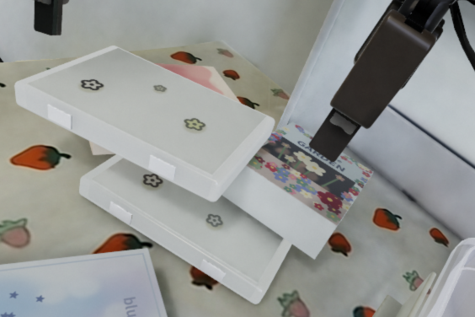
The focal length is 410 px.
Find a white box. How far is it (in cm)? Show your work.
Pixel: (227, 137)
Opposite edges: (55, 66), (247, 162)
Size in pixels = √((247 − 55)² + (162 − 66)²) = 215 px
Real size ≈ 20.2 cm
Distance = focal length × real size ÷ size in pixels = 410 × 20.2 ÷ 215 = 38.5 cm
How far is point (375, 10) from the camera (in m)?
0.483
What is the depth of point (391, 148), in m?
0.602
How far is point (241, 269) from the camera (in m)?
0.365
